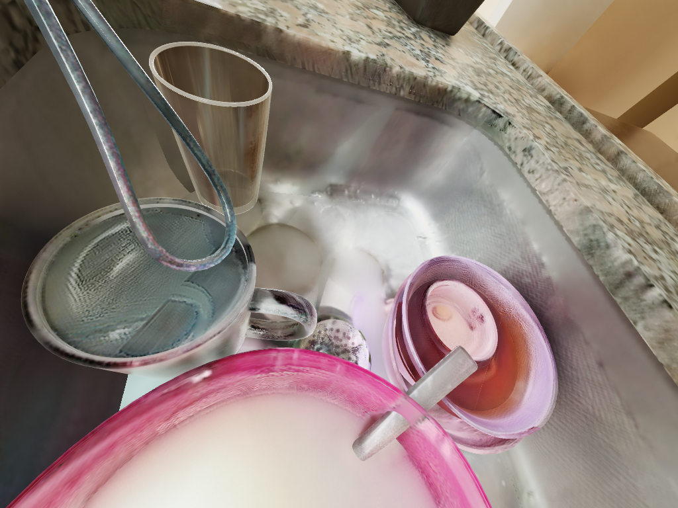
Weighing point 516,398 against the grey utensil at pixel 426,392 for camera distance, the nearer is the grey utensil at pixel 426,392.
In the depth comparison of point 222,395 and point 504,226, the closer one is point 222,395.
The camera sees point 353,286 at a depth of 23.0 centimeters.
When point 530,490 and point 626,498 are compared by distance to the camera, the closer is point 626,498.
